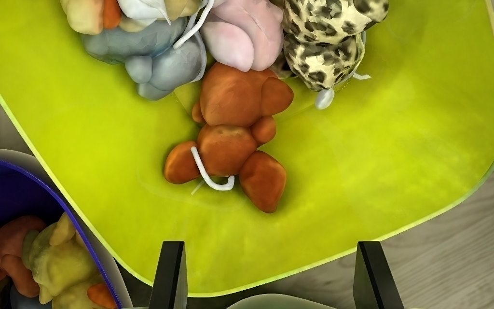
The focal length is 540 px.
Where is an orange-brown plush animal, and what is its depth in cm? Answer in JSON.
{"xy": [234, 128], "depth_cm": 28.0}
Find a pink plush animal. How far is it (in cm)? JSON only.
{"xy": [243, 45], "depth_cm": 25.6}
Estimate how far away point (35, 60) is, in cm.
24.8
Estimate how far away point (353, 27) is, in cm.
24.0
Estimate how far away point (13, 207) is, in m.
0.342
